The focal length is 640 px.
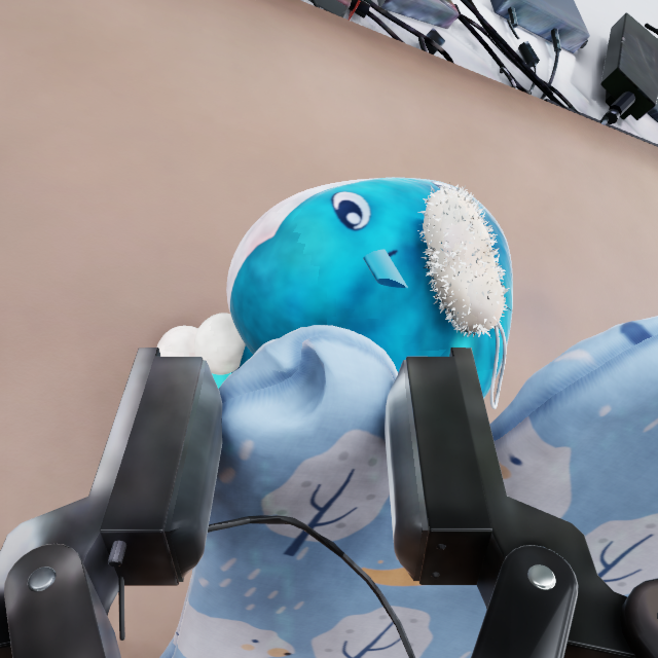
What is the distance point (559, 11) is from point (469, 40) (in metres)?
0.19

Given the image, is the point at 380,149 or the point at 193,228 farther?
the point at 380,149

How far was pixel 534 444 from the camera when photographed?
15.3cm

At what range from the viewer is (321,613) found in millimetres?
198

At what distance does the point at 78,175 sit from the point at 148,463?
32.8 centimetres

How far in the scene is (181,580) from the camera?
0.12 metres

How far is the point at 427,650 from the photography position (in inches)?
8.41

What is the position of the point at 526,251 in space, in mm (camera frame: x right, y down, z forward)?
(185, -73, 598)

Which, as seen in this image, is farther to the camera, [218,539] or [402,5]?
[402,5]

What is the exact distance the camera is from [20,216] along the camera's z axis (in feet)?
1.21

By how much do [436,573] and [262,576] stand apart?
77 mm

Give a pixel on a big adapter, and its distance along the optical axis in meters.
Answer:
[623,80], 0.831 meters

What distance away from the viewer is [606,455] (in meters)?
0.16

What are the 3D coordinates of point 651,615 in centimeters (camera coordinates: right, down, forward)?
(4.9, 4.3, 9.7)

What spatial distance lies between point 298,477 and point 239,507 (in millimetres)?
19

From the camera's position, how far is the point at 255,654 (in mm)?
217

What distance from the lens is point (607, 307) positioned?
2.022 ft

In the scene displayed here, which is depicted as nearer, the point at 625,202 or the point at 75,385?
the point at 75,385
